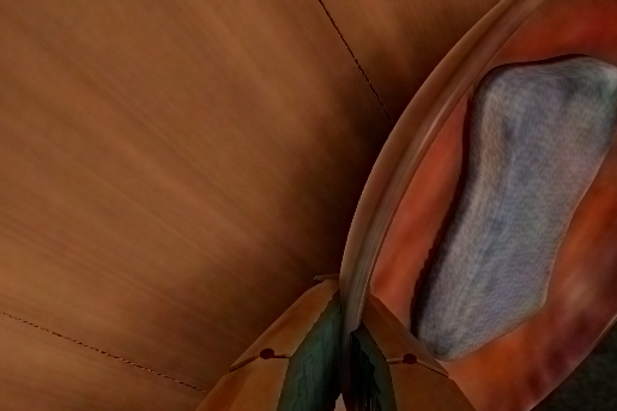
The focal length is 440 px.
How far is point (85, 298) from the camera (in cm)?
15.5
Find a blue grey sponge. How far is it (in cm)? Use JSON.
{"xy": [503, 280], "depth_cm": 18.5}
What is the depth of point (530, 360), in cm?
23.7
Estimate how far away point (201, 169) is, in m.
0.156
